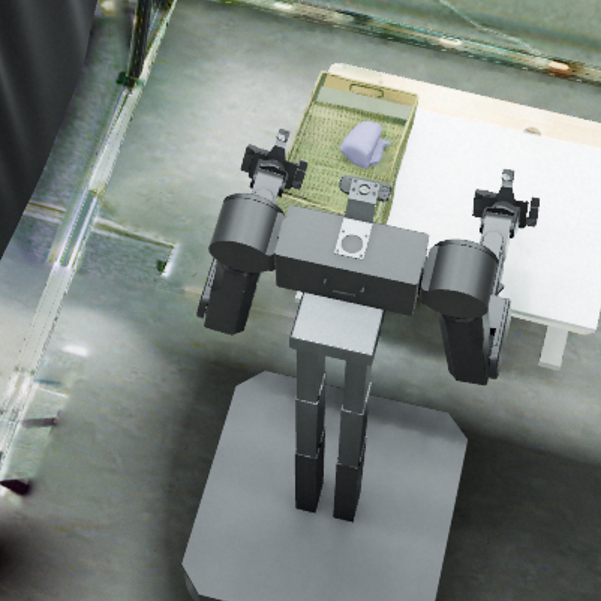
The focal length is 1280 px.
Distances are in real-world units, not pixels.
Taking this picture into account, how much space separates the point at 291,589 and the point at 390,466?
39.3cm

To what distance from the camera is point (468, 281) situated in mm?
2253

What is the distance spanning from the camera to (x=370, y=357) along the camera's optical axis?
2.310 metres

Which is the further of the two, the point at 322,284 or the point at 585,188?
the point at 585,188

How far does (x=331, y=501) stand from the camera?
3135 mm

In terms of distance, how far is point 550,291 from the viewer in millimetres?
2995

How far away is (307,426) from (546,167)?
971mm

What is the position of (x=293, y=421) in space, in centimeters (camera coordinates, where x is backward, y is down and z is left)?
(-323.7, 30.6, 1.9)

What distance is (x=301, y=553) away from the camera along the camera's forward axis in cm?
307.2

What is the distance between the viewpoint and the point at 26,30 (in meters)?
3.487

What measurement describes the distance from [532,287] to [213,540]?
971 millimetres

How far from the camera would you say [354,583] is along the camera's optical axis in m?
3.036

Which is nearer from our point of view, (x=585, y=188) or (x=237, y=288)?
(x=237, y=288)

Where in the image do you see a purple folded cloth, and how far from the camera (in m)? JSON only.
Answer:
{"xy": [355, 144], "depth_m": 3.124}

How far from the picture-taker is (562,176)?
3.153 metres

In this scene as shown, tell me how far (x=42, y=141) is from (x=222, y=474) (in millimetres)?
1251

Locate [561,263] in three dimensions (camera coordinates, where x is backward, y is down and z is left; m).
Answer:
(-3.033, -0.089, -0.617)

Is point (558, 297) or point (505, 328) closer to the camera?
point (505, 328)
